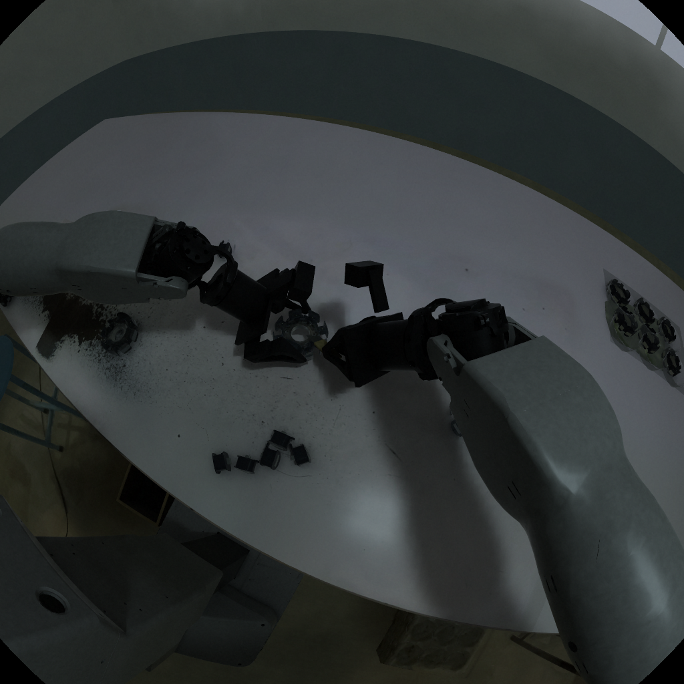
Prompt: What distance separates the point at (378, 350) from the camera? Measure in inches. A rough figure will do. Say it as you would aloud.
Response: Thirteen inches.

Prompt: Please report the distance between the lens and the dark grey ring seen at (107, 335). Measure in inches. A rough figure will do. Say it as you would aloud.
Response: Twenty inches.

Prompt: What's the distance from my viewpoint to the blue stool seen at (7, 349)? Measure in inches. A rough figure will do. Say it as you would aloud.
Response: Twenty-nine inches.

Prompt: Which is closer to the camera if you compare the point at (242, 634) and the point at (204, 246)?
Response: The point at (204, 246).

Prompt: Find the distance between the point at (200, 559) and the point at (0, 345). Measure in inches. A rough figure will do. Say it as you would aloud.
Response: Forty-eight inches.

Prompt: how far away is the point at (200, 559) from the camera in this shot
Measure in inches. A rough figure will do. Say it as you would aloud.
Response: Twenty inches.

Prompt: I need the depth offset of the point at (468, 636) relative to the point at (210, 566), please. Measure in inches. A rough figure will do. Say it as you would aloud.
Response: Ten inches.

